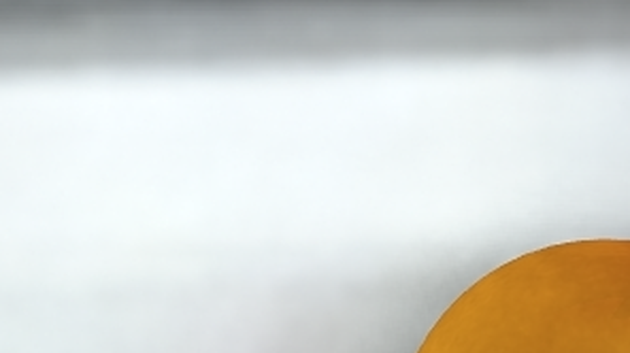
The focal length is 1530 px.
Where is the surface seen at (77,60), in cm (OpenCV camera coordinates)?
(-3.3, -1.6, 21.5)

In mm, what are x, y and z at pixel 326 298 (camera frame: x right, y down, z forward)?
(2, 17, 215)

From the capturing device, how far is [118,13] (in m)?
0.215

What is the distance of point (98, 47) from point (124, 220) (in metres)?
0.025

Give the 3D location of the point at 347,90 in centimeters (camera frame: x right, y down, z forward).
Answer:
(0.5, -1.2, 21.4)

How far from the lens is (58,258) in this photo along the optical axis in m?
0.216

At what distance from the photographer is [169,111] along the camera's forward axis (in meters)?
0.215

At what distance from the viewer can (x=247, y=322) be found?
0.706ft

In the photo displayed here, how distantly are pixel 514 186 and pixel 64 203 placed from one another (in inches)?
2.48

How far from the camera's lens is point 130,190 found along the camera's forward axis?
215 millimetres

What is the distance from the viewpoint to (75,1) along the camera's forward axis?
8.47 inches

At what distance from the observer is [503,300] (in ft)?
0.591

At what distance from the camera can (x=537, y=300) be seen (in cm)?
17.8

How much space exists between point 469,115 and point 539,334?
0.157 ft

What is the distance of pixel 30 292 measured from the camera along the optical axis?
216mm

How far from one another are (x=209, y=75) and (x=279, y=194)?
0.019m
